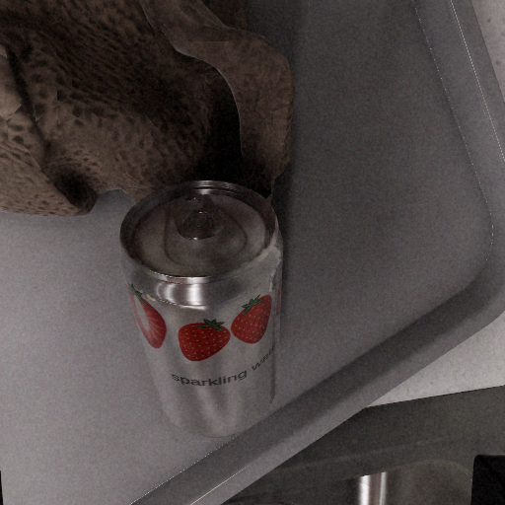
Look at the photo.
For the jaws to point directly at the spot at pixel x=248, y=288, the camera frame direction is up.
In the wrist camera image, pointing straight at the spot at pixel x=350, y=77 requires the gripper to move up.
Measured left/right from the fingertips, the spot at pixel x=454, y=289 sits 0.12m right.
Compared with the jaws, the spot at pixel x=350, y=77 is off to the right.
The lateral shift required before the jaws line up with the silver can at x=222, y=382 is 0.01m left.
